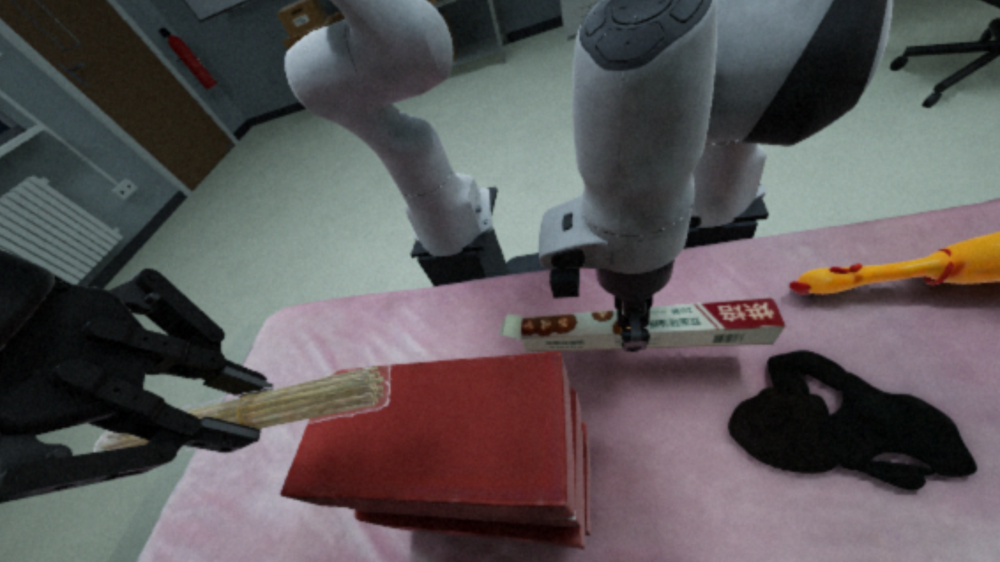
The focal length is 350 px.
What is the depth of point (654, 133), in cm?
20.9
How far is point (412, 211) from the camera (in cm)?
69.6
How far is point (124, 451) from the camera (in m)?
0.182
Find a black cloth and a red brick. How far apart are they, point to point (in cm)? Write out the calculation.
Black cloth: at (898, 421), depth ~ 37.2 cm
Red brick: at (509, 432), depth ~ 27.0 cm
Offset across the image ~ 41.3 cm
Depth offset = 37.2 - 27.0 = 10.2 cm
Straight-line distance = sqrt(offset across the image**2 + depth offset**2) = sqrt(41.3**2 + 10.2**2) = 42.5 cm
